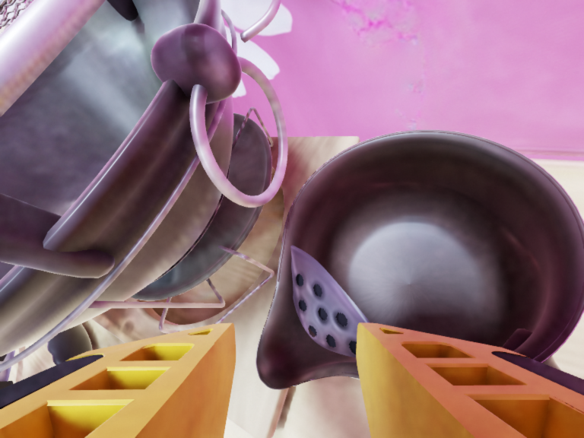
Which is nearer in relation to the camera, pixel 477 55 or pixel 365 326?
pixel 365 326

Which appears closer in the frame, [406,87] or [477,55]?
[477,55]

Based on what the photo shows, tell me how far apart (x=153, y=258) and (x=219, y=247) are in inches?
2.69

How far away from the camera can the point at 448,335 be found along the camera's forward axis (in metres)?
0.14

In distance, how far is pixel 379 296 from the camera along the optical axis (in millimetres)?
162

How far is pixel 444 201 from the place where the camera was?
153 mm

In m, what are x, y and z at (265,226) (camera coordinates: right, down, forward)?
(-0.023, 0.006, 0.230)

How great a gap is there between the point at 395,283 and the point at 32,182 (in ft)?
0.91

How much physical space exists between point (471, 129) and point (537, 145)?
0.143 ft

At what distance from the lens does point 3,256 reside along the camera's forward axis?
0.06 meters

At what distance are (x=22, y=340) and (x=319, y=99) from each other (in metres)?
0.22

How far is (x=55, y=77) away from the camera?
203 mm

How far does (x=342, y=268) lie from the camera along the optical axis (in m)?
0.17

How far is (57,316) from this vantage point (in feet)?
0.27

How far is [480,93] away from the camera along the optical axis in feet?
0.52

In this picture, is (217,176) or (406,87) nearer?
(217,176)

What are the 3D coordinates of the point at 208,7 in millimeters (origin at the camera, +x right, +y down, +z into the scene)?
(-28, -70, 86)
